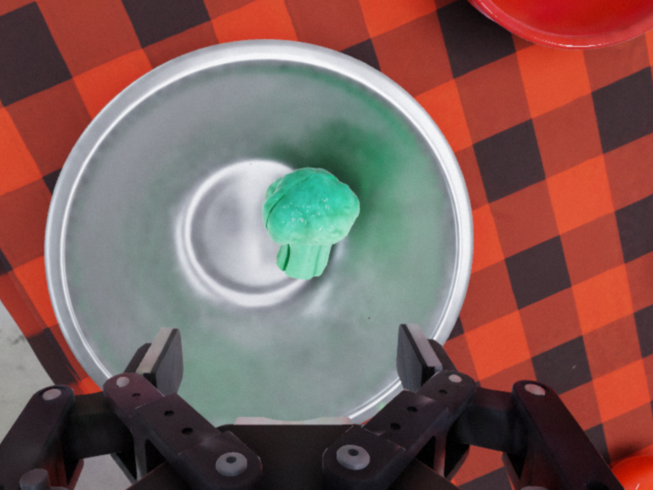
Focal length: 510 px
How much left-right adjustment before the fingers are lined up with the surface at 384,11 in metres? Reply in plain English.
Probably 0.053 m right.
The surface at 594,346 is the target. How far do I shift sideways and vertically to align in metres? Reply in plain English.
About 0.218 m right and 0.079 m down.
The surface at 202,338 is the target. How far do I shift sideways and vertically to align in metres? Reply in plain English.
Move 0.051 m left and 0.044 m down to align with the surface at 202,338.
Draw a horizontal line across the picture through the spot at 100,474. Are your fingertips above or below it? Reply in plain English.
In the picture, the fingertips are above the spot at 100,474.
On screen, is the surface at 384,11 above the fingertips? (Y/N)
Y.
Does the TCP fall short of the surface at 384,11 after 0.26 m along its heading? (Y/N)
N
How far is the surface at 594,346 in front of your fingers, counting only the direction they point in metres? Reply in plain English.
0.139 m from the fingertips.
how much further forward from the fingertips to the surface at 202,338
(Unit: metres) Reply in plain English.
About 0.082 m, forward only.
